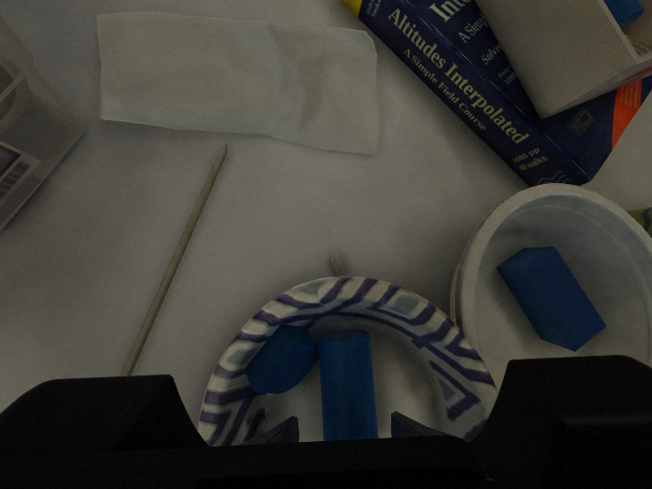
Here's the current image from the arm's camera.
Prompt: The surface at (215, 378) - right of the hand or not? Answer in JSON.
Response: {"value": false}

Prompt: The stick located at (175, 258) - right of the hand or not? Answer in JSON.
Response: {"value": false}

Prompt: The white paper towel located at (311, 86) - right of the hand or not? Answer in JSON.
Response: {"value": false}

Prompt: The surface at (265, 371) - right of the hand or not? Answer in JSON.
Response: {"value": false}

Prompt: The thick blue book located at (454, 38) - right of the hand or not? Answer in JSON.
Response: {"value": true}

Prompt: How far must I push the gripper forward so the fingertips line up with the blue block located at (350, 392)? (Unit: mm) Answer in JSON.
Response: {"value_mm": 20}

